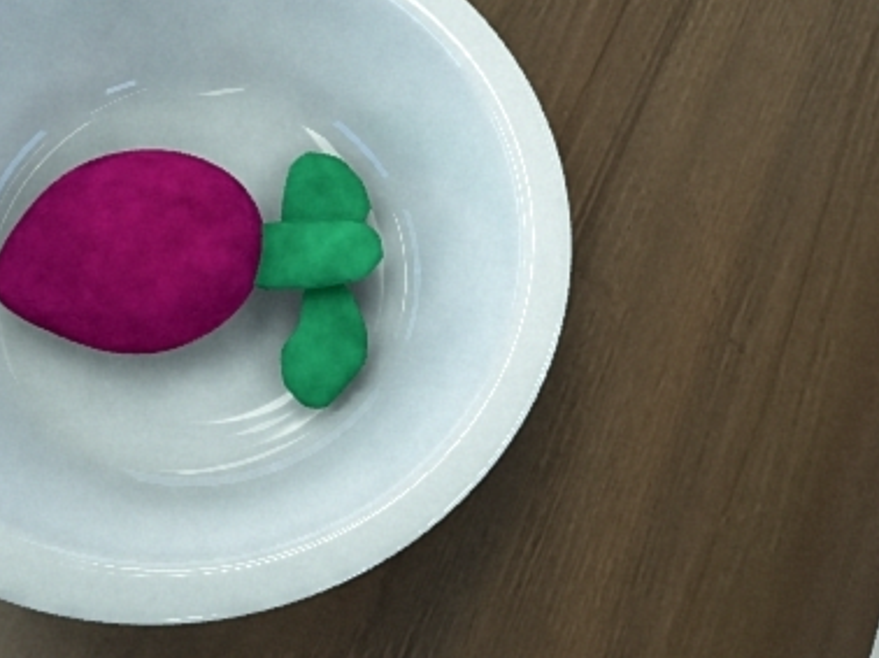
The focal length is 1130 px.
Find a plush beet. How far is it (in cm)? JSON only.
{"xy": [126, 215], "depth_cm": 31.6}
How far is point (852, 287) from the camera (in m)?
0.419
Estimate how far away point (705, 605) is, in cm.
37.2
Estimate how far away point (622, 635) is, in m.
0.362
